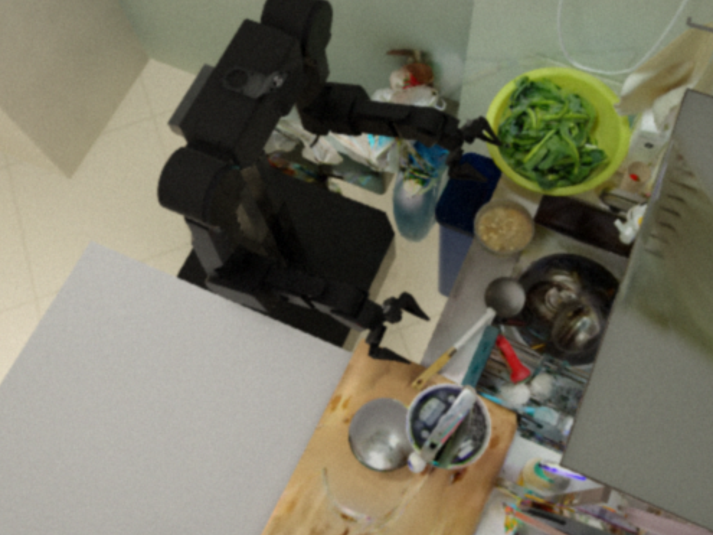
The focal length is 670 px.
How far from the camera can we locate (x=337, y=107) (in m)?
1.61

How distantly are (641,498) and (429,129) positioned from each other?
0.88m

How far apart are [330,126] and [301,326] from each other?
2.411ft

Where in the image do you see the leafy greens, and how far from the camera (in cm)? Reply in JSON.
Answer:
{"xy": [552, 94], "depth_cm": 166.3}

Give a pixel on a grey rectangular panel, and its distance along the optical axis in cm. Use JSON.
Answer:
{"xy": [687, 317], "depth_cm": 106.7}

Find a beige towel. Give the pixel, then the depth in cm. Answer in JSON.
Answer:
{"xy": [689, 65], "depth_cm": 136.4}

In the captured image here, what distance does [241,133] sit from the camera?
1197 millimetres

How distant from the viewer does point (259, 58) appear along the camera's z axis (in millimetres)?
1249

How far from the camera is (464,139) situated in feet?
4.92

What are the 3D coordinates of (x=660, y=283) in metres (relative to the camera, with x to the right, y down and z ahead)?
(0.502, 0.026, 1.090)

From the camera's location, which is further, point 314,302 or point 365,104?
point 365,104

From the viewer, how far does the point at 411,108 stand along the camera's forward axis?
1.54m

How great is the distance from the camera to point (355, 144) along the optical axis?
2140mm

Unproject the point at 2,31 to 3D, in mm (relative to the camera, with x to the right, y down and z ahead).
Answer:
(-1087, -726, 2096)

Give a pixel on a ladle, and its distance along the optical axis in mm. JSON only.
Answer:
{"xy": [507, 293], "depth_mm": 1611}

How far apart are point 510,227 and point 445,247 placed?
34.8cm

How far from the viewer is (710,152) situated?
1169 millimetres

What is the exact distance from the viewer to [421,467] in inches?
49.21

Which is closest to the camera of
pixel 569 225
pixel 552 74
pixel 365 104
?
pixel 365 104

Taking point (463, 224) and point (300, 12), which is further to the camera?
point (463, 224)

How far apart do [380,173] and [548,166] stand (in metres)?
0.80
